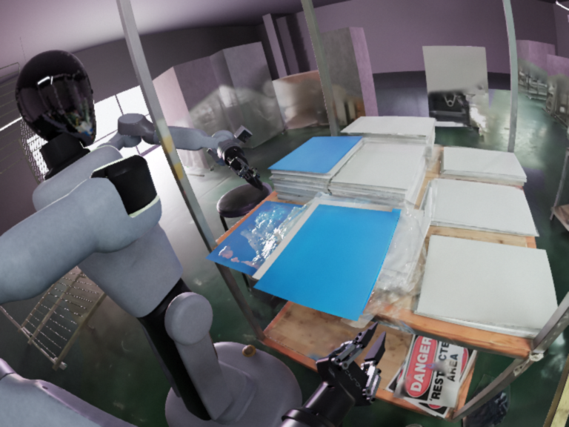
Input: Estimate the distance from the camera to the blue sheet located at (344,255).
Output: 59.3 cm
Input: What's the camera depth reading for the point at (204,356)?
Output: 64.8 cm
Input: How far apart are the blue sheet located at (344,255) and the danger sign located at (470,356) in real space, point to point?
Output: 84.5 cm
Input: Is it the case that the point at (333,132) is closer to the camera than the danger sign located at (470,356)?
Output: no
Input: The point at (26,265) — depth?
Output: 17.3 cm
